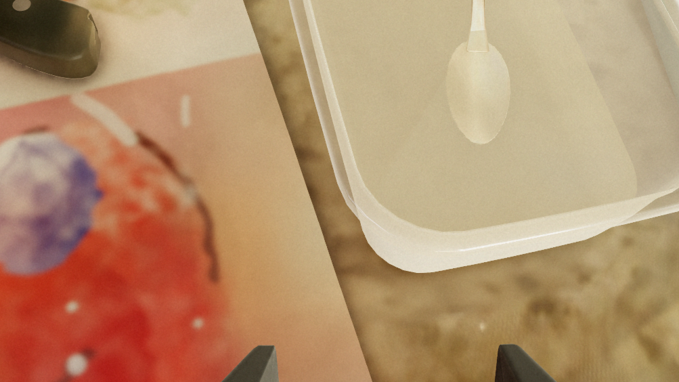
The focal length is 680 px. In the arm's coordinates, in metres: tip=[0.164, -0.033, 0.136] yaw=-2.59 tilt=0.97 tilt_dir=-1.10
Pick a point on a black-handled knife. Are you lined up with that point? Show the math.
Black-handled knife: at (8, 9)
Where the gripper would land if it went straight down: below the picture
Gap right in the picture ≈ -0.111 m
Gap up in the picture ≈ 0.126 m
Picture right, in the arm's axes = (cos(yaw), sin(yaw)) = (cos(-2.59), sin(-2.59)) = (-0.852, -0.524)
Picture up, in the arm's axes = (-sin(yaw), cos(yaw)) = (0.524, -0.852)
Move = gap right × picture right + gap up × picture up = -0.111 × (-0.852, -0.524) + 0.126 × (0.524, -0.852) = (0.161, -0.049) m
New position = tip + move = (0.164, -0.033) + (0.161, -0.049) = (0.325, -0.082) m
Length of the move = √(0.161² + (-0.049)²) = 0.168 m
Lined up (within 0.02 m)? 0.168 ≥ 0.02, so no
